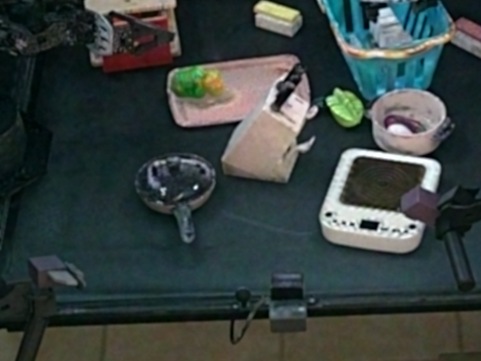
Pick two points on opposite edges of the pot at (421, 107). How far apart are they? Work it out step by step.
True span ≈ 12.0 cm
Edges: (375, 138), (442, 104)
Span in the image = sqrt((442 - 375)^2 + (138 - 104)^2) = 75 px
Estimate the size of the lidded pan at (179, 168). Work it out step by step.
True span ≈ 11.8 cm
Edges: (136, 178), (214, 178)
Span in the image = 214 - 136 = 78 px
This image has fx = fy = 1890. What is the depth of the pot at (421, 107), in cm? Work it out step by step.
Depth = focal length * true span / span in the image = 1890 * 12.0 / 75 = 302.4 cm
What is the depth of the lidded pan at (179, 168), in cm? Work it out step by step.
Depth = focal length * true span / span in the image = 1890 * 11.8 / 78 = 285.9 cm
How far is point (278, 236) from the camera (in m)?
2.791
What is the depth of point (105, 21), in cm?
279.7
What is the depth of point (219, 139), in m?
2.966
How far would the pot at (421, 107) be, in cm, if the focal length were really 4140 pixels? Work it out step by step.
Depth = focal length * true span / span in the image = 4140 * 12.0 / 75 = 662.4 cm
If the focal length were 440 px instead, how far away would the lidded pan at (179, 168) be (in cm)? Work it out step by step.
Depth = focal length * true span / span in the image = 440 * 11.8 / 78 = 66.6 cm
